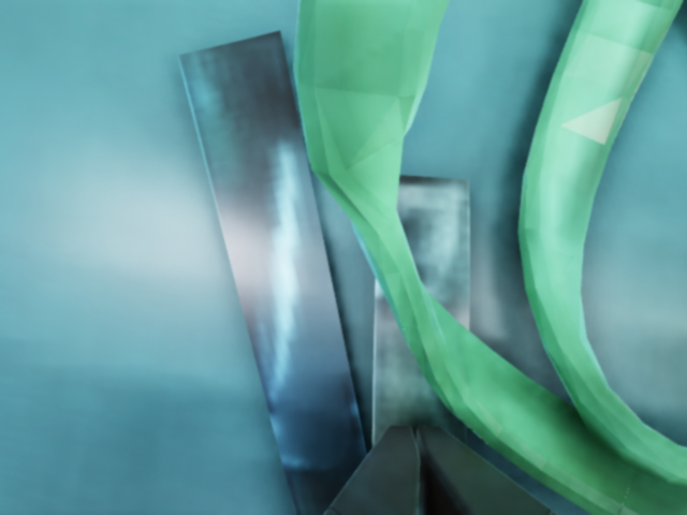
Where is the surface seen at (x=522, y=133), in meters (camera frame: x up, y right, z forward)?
(0.023, 0.034, 0.109)

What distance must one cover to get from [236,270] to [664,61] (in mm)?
89

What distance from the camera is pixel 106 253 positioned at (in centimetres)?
11.2

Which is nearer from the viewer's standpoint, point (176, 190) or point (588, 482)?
point (588, 482)

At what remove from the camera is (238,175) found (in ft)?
0.353

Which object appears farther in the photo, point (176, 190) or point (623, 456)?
point (176, 190)

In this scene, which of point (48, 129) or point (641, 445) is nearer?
point (641, 445)

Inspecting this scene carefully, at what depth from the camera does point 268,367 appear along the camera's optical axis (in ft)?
0.352

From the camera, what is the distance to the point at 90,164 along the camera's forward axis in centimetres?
11.2

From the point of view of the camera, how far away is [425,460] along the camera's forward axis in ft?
0.295

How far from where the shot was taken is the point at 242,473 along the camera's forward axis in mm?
111

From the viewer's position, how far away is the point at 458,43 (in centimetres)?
10.9

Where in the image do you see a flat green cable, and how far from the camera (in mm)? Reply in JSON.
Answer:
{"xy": [605, 49], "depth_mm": 97}

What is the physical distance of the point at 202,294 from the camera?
0.111 m

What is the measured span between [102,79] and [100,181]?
0.019 m

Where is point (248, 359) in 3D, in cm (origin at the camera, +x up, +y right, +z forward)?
(-1.9, -1.8, 11.1)

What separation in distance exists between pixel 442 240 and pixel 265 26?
5.2 cm

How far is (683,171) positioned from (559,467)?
60 mm
